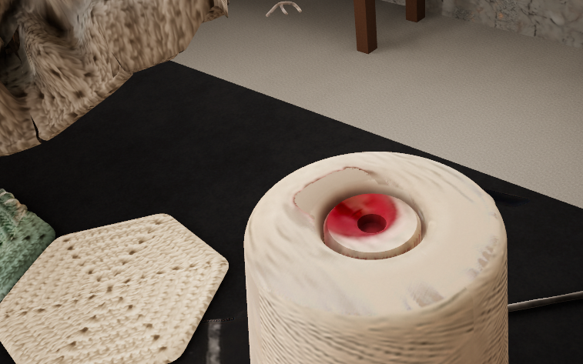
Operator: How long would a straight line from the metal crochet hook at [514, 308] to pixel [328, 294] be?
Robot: about 239 mm
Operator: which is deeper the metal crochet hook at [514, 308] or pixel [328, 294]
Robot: the metal crochet hook at [514, 308]
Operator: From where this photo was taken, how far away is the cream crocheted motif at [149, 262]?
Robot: about 494 mm
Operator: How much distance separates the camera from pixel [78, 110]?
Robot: about 484 mm
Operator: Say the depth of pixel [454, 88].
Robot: about 2042 mm
